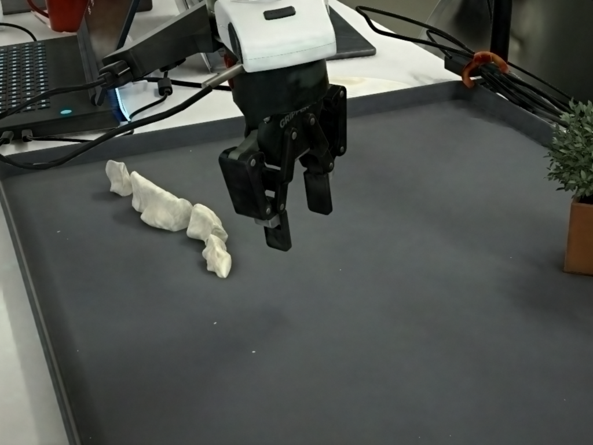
Prompt: Point (164,177) further away than point (75,333)?
Response: Yes.

Prompt: Estimate the distance between the camera and the potted plant located at (583,153). Round it.
Response: ~89 centimeters.

Prompt: Depth estimate for point (512,320), please. Round it.
Response: ~87 centimeters.

Prompt: How far away from the viewer does point (336,144) sit? Round it.
Response: ~88 centimeters.

Prompt: Point (324,57): less than 50 centimeters from camera?
Response: No.

Prompt: How much further from the camera does point (185,7) appear to be than point (197,424)? Round it.
Response: ~73 centimeters.

